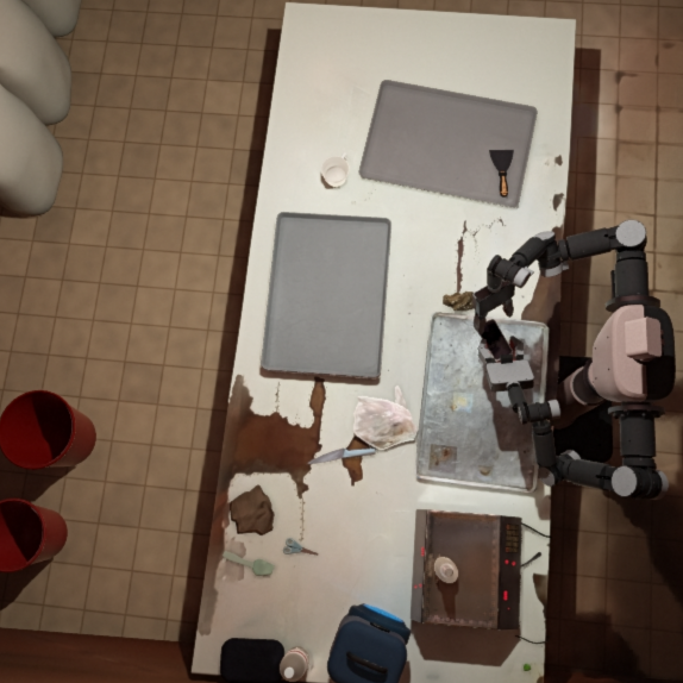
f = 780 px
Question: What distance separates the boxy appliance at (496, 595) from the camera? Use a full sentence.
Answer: The z-distance from the camera to the boxy appliance at (496, 595) is 2.68 m.

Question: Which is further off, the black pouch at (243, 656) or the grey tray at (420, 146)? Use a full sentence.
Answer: As for the black pouch at (243, 656) and the grey tray at (420, 146), the farther away is the grey tray.

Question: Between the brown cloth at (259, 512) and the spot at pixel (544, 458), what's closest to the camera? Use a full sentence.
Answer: The nearer to the camera, of the brown cloth at (259, 512) and the spot at pixel (544, 458), is the spot at pixel (544, 458).

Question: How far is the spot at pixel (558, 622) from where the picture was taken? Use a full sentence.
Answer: From where the picture was taken, the spot at pixel (558, 622) is about 3.62 m away.

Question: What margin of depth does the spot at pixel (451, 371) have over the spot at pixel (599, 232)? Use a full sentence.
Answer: In this image, the spot at pixel (451, 371) is behind the spot at pixel (599, 232) by roughly 0.49 m.

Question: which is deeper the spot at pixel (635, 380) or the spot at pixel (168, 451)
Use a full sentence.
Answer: In terms of distance to the camera, between the spot at pixel (635, 380) and the spot at pixel (168, 451) the larger belongs to the spot at pixel (168, 451).

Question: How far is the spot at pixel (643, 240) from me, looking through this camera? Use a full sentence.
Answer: The depth of the spot at pixel (643, 240) is 2.52 m.

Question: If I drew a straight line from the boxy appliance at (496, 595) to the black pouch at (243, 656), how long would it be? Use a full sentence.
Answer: The boxy appliance at (496, 595) and the black pouch at (243, 656) are 0.92 m apart.

